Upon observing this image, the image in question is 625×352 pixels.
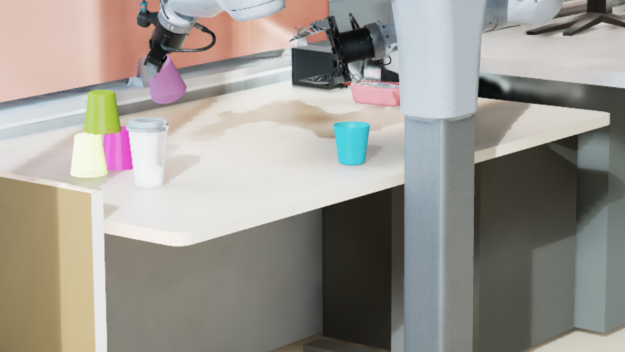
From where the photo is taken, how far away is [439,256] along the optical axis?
3.965m

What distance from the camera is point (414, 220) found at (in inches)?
156.97

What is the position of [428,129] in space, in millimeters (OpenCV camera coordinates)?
(230, -91, 3929)

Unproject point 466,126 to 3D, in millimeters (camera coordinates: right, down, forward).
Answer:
(307, -99, 3969)

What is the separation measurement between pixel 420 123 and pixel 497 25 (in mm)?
416

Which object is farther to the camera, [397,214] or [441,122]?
[397,214]

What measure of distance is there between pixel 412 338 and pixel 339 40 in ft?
2.083

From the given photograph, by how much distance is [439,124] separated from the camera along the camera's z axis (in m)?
3.910

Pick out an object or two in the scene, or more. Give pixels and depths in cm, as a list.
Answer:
- blue plastic cup (354, 146): 410.8 cm
- green plastic cup (105, 113): 403.1 cm
- yellow plastic cup (90, 155): 401.2 cm
- coffee cup (153, 155): 390.4 cm

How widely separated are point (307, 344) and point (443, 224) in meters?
1.381

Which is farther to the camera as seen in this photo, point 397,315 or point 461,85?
point 397,315

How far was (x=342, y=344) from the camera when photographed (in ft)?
17.247

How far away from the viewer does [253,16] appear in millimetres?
3592

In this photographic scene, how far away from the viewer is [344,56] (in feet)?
13.519

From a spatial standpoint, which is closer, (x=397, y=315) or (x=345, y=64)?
(x=345, y=64)

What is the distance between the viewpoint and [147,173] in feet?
12.838

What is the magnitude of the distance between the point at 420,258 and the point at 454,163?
206mm

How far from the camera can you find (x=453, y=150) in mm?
3944
